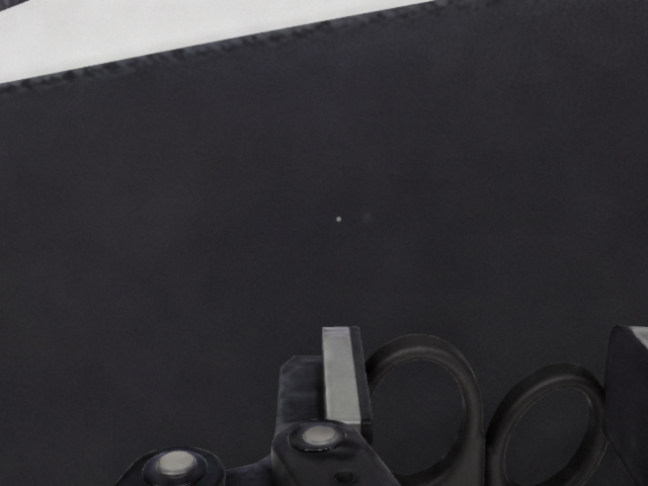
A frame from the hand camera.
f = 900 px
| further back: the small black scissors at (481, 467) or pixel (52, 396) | pixel (52, 396) |
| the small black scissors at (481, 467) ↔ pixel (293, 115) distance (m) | 0.09 |
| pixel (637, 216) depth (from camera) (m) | 0.22 |
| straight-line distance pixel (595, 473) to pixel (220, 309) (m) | 0.10 |
